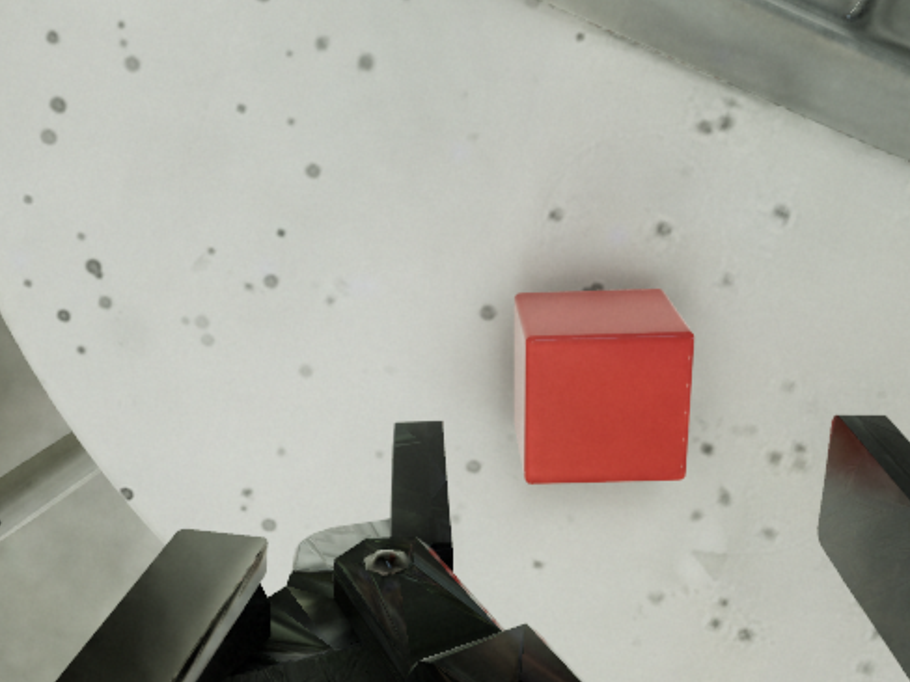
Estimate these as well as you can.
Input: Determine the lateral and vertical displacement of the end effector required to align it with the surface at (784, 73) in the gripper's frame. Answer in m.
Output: To line the gripper up with the surface at (784, 73) in its own frame, it should move 0.035 m right and 0.051 m up.
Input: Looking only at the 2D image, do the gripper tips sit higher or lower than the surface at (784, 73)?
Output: The gripper tips are lower in the 2D image.
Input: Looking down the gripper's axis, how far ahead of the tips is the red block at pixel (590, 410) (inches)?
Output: Along the tool axis, the red block at pixel (590, 410) sits beyond the tool tip by 1.3 in.
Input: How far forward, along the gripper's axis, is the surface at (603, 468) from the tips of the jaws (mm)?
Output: Measured along the approach axis, the fingertips are short of the surface at (603, 468) by 32 mm.
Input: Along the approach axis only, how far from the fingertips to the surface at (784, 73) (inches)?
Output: In the gripper's forward direction, the gap from the tips to the surface at (784, 73) measures 2.3 in.
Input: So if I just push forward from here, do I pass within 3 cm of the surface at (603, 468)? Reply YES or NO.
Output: YES
